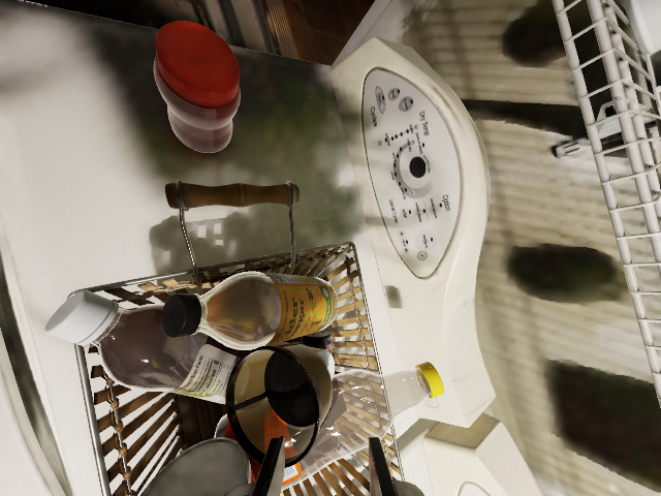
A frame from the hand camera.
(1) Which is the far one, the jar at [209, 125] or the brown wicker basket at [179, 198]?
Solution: The jar.
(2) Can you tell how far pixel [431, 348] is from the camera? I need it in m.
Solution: 0.410m.
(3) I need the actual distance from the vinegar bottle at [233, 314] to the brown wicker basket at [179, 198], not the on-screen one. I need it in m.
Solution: 0.097m.
